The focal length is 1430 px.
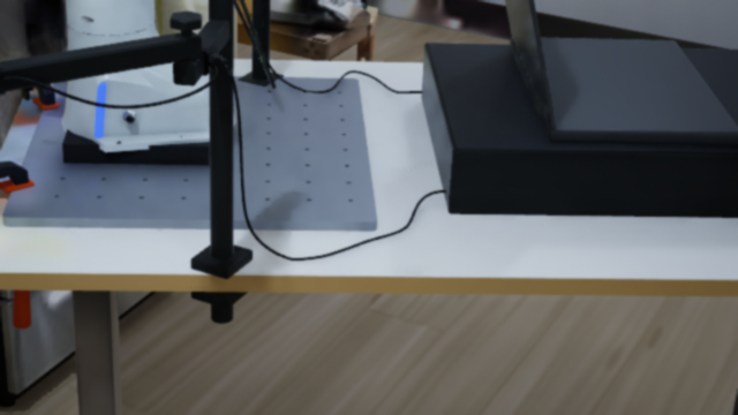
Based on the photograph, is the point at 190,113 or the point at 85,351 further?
the point at 85,351

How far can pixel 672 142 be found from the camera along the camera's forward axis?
174.7cm

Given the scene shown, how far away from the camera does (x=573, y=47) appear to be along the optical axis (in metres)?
2.000

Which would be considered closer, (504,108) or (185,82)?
(185,82)

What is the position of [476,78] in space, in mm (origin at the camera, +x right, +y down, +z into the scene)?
(146, -174, 1927)

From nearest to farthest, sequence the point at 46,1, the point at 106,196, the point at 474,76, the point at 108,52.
the point at 108,52, the point at 106,196, the point at 474,76, the point at 46,1

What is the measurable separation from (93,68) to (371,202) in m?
0.526

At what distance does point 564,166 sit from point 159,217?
49.1cm

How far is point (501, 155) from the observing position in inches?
67.68

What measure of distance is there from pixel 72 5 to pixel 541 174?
2.019 ft

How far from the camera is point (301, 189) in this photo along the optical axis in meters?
1.770

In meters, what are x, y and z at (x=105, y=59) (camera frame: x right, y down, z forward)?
(-0.241, -0.136, 1.305)

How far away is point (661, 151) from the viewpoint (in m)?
1.733

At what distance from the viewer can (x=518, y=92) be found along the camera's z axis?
188.7 cm

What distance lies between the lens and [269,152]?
1.866 m

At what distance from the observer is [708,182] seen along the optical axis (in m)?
1.751

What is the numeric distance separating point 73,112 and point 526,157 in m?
0.581
